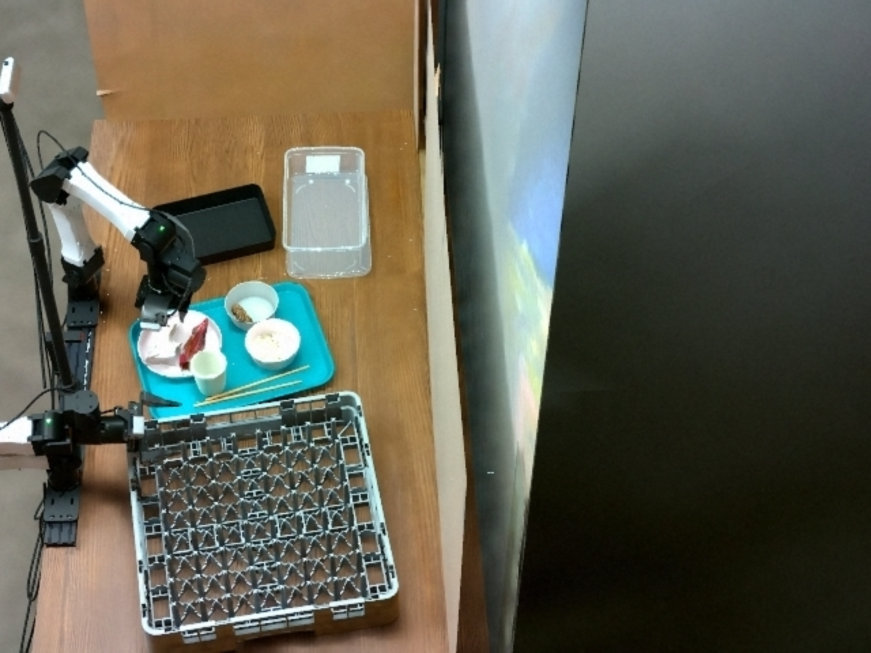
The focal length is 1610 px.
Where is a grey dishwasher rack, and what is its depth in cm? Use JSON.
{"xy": [349, 619], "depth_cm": 309.6}
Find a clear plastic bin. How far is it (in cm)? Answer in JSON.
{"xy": [317, 202], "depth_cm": 381.1}
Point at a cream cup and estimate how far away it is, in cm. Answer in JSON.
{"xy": [204, 372], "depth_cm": 349.1}
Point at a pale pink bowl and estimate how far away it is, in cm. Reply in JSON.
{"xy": [274, 327], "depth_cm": 355.3}
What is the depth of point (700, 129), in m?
1.768
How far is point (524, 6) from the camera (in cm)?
215.9
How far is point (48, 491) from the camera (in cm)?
330.7
